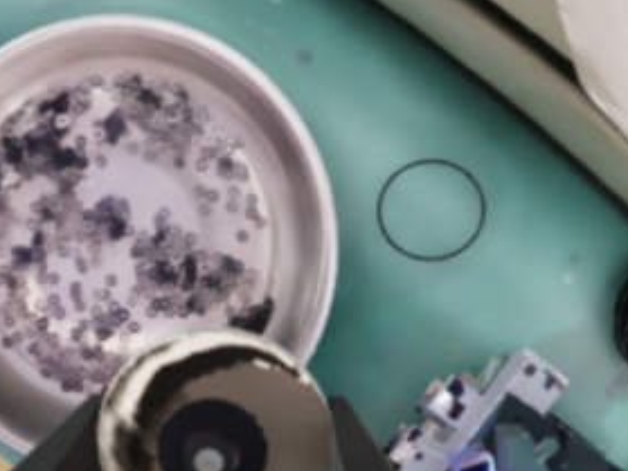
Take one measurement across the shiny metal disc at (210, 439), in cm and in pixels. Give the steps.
Physical span: about 3.8 cm
Edge pixels: (99, 439), (330, 439)
Span in the image = 330 - 99 = 231 px
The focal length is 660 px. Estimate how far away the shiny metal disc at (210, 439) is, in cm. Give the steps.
Distance = focal length * physical span / span in the image = 660 * 3.8 / 231 = 10.9 cm
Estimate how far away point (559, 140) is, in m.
0.19
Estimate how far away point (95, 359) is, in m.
0.20
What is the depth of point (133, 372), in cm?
10.2
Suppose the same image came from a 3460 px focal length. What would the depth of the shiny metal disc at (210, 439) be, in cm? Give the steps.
Distance = focal length * physical span / span in the image = 3460 * 3.8 / 231 = 56.9 cm
